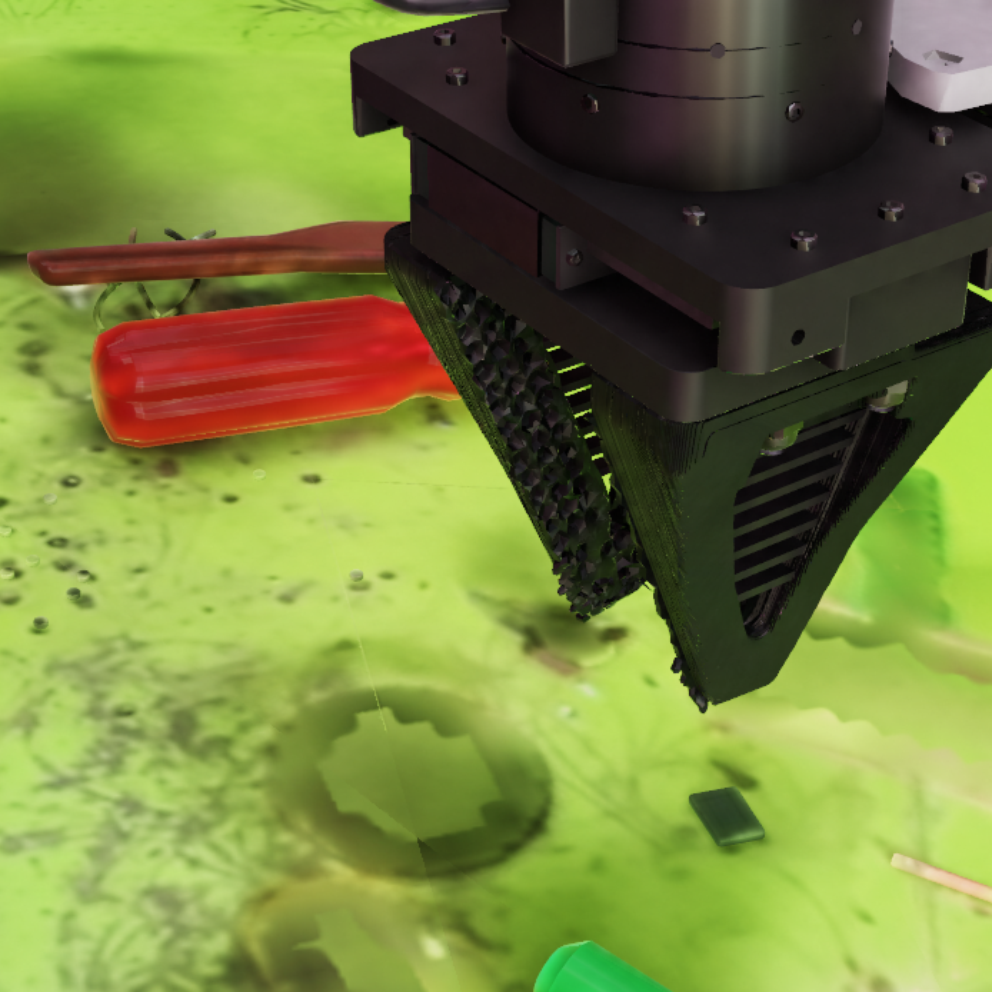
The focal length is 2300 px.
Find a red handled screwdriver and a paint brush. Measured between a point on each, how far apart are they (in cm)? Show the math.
Red handled screwdriver: at (286, 380), depth ~ 58.1 cm
Paint brush: at (126, 266), depth ~ 62.3 cm
Gap in the image plane ~ 6.0 cm
Depth gap = 62.3 - 58.1 = 4.2 cm
Straight-line distance = sqrt(gap in the image plane**2 + depth gap**2) = sqrt(6.0**2 + 4.2**2) = 7.3 cm
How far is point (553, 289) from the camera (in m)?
0.335
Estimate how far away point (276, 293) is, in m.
0.655
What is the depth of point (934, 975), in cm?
46.8
